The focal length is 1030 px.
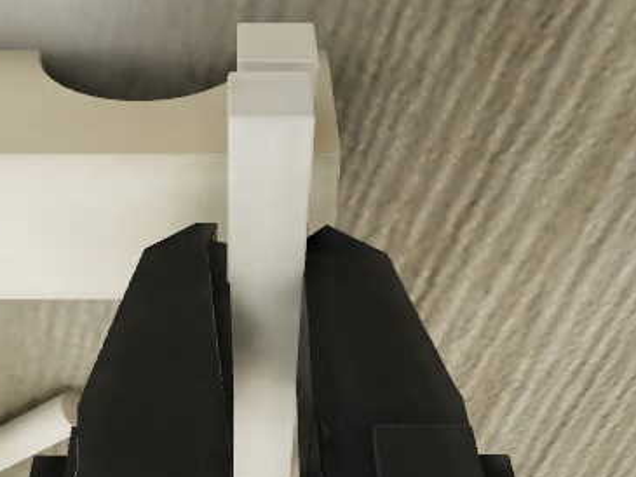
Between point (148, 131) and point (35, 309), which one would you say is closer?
point (148, 131)

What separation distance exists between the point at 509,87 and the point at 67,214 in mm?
78

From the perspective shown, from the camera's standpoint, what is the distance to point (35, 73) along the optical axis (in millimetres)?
162

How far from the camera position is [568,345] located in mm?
223

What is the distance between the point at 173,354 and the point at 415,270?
9.6 centimetres

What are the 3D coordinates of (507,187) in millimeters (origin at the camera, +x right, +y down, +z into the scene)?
(35, -9, 194)

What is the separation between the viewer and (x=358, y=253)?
0.444 ft

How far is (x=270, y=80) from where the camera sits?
0.121 m

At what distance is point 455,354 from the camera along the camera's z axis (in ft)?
0.731

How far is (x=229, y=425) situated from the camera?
0.372 feet

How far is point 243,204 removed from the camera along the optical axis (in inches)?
4.86

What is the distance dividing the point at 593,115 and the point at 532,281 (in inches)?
1.56

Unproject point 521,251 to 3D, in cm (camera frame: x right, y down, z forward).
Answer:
(3.9, 0.2, 20.4)

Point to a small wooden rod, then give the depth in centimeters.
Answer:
(32, 439), 22.1 centimeters

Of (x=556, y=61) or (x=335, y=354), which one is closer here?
(x=335, y=354)

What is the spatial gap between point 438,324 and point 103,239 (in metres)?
0.084

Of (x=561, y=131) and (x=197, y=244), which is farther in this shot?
(x=561, y=131)

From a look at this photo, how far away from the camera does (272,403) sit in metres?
0.148
